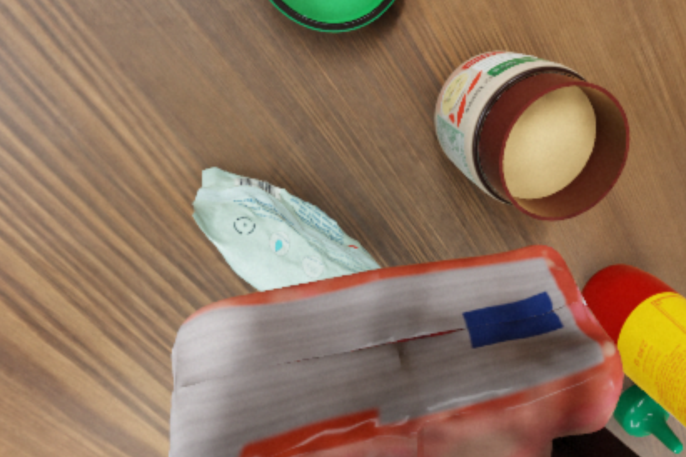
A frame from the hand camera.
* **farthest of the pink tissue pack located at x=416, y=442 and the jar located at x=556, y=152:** The jar.
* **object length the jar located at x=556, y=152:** 4 in.
